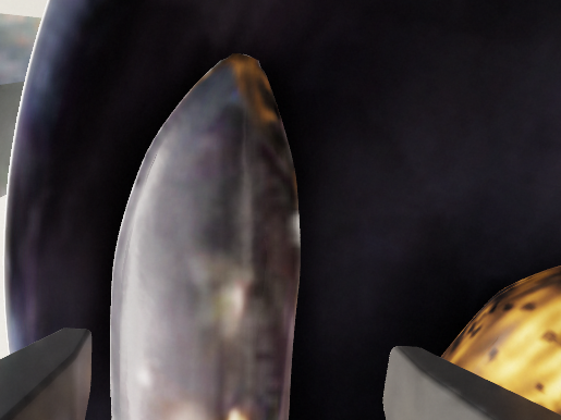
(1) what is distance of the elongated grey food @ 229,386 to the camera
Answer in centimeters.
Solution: approximately 11.7 cm
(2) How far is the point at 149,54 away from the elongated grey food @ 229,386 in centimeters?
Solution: approximately 5.8 cm
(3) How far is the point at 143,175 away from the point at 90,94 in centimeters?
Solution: approximately 1.7 cm
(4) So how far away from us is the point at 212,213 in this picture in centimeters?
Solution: approximately 11.1 cm
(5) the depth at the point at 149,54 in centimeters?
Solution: approximately 12.2 cm
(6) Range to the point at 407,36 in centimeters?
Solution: approximately 12.9 cm
